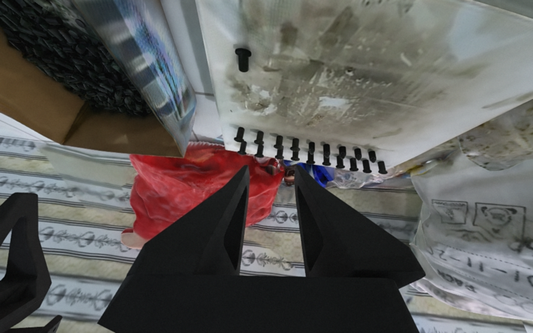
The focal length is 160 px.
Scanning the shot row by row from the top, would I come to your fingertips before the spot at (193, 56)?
no

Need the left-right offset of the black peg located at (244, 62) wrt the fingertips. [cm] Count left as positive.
+2.4

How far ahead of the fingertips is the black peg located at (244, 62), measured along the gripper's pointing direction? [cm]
7.5

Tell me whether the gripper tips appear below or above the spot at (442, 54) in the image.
below

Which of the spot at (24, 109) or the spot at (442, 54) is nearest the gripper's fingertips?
spot at (442, 54)

